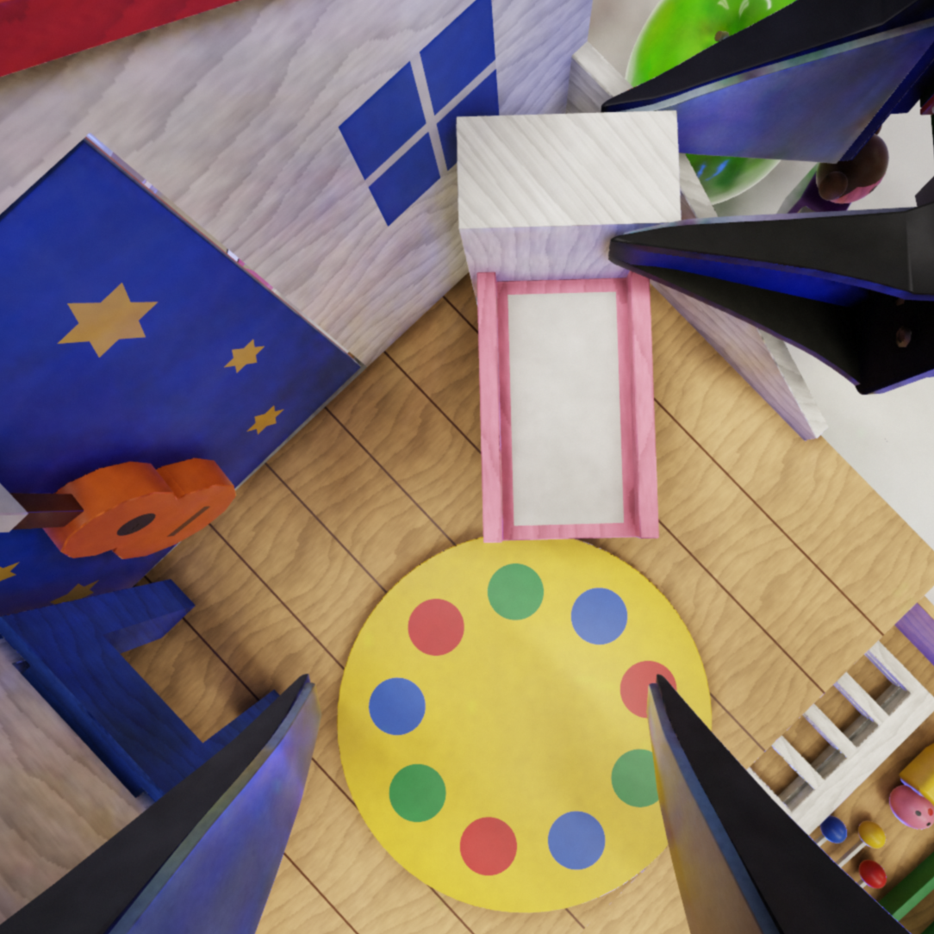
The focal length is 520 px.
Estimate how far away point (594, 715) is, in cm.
18.2
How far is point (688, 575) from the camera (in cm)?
18.9
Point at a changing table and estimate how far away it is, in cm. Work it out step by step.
Pixel: (598, 422)
Edges: (564, 279), (571, 538)
Span in pixels = √((571 − 564)² + (538 − 279)²) = 259 px
True span ≈ 7.2 cm
Depth = focal length × true span ÷ span in pixels = 520 × 7.2 ÷ 259 = 14.5 cm
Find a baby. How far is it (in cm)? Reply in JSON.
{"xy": [930, 779], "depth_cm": 21.7}
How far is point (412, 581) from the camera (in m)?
0.184
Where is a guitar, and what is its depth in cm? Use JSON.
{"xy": [82, 519], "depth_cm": 11.5}
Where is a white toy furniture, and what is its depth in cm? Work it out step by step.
Pixel: (516, 231)
Edges: (458, 210), (680, 203)
Span in pixels = √((680 − 458)² + (210 − 203)²) = 222 px
True span ≈ 5.0 cm
Depth = focal length × true span ÷ span in pixels = 520 × 5.0 ÷ 222 = 11.7 cm
